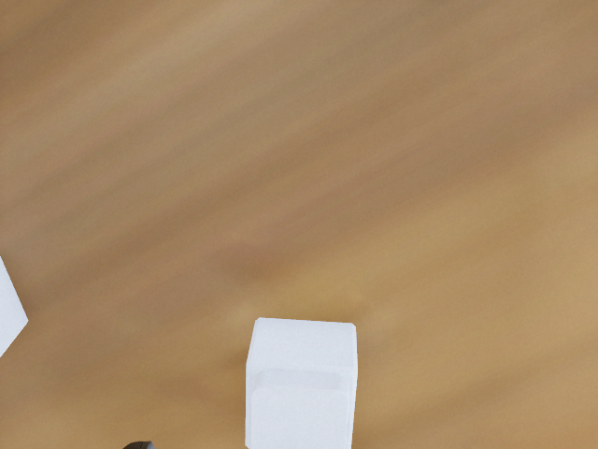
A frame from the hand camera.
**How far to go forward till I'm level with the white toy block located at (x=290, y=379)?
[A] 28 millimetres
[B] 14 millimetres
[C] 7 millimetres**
A

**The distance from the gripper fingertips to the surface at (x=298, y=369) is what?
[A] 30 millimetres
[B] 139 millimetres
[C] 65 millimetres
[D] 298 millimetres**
A

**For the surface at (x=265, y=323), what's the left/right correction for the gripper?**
left 10 millimetres

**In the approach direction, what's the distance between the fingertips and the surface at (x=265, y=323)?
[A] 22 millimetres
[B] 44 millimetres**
B

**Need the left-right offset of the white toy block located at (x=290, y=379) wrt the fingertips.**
left 4 millimetres

